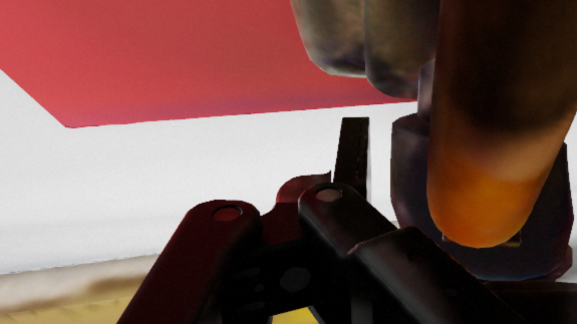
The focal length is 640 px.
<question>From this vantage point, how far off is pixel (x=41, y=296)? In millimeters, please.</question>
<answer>Around 618 millimeters.</answer>
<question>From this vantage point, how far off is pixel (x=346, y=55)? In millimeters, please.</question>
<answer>Around 214 millimeters.</answer>
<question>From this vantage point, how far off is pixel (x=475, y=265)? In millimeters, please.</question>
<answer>Around 209 millimeters.</answer>
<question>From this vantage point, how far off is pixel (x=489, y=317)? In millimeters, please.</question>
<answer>Around 81 millimeters.</answer>
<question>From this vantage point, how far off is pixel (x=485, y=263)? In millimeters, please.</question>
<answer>Around 207 millimeters.</answer>
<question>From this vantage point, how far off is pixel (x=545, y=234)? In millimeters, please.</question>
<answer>Around 199 millimeters.</answer>
